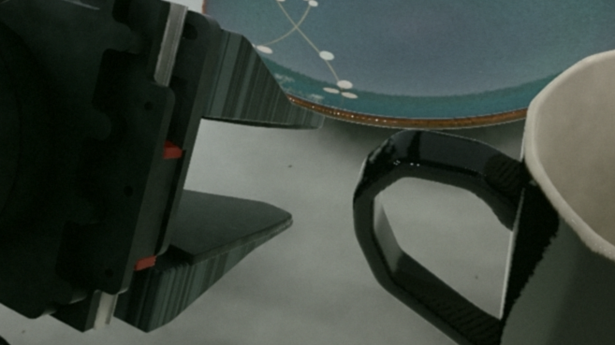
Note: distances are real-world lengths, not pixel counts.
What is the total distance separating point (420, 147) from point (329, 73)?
18.6 cm

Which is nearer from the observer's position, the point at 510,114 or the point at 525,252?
the point at 525,252

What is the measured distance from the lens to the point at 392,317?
0.26 metres

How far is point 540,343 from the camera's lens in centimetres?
16.2

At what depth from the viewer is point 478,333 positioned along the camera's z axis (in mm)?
203

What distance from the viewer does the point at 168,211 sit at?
0.569 ft

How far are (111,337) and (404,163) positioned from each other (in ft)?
0.47

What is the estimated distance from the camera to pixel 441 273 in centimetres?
27.1

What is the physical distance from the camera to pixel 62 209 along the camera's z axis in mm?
163

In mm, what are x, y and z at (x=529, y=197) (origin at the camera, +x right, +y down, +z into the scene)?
(46, 5, 151)

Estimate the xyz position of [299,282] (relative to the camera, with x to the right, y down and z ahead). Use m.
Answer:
(-0.003, 0.041, 0.270)

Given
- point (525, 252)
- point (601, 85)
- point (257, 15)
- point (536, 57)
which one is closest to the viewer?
point (525, 252)

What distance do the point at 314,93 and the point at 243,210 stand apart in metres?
0.10

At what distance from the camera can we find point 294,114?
219 mm

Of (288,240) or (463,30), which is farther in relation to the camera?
(463,30)

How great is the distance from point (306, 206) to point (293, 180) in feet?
0.06

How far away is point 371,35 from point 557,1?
98mm

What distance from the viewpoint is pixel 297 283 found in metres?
0.27

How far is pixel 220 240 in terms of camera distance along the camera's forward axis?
0.673 feet

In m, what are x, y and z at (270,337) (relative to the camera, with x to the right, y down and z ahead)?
(-0.013, 0.058, 0.253)

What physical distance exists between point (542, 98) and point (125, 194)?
96 mm

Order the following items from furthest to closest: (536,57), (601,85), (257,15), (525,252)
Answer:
(257,15), (536,57), (601,85), (525,252)
